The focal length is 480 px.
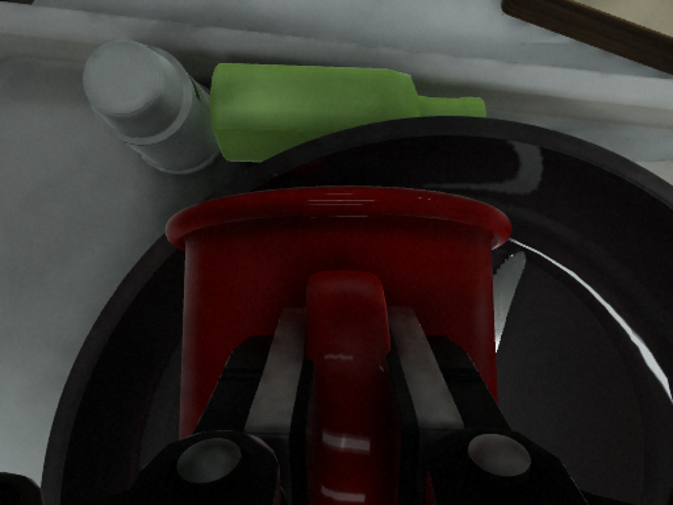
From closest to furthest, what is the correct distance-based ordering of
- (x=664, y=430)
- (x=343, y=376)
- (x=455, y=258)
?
1. (x=343, y=376)
2. (x=455, y=258)
3. (x=664, y=430)

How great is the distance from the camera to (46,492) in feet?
0.59

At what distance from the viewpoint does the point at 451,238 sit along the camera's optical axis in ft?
0.33

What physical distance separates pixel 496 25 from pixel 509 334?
15.7 cm

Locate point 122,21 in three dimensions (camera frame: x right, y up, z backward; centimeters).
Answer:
(-9.3, 10.1, -21.0)

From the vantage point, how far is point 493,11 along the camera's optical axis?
0.807 ft

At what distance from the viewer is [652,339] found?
23.5cm

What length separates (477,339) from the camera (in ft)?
0.34

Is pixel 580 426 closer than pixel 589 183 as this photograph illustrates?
No

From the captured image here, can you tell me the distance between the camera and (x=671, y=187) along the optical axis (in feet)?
0.61

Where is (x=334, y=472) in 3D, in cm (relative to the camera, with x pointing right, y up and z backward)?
(0.0, -2.8, -6.0)

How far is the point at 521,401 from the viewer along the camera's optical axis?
0.24 m

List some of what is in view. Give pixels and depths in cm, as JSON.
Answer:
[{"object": "white container", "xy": [151, 112], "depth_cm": 16.9}]

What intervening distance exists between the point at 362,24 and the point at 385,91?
69 millimetres

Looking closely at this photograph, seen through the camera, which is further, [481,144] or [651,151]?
[651,151]

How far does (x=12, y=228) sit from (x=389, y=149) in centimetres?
18.6

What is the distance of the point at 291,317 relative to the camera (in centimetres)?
7.7

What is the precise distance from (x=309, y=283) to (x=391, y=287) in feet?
0.07
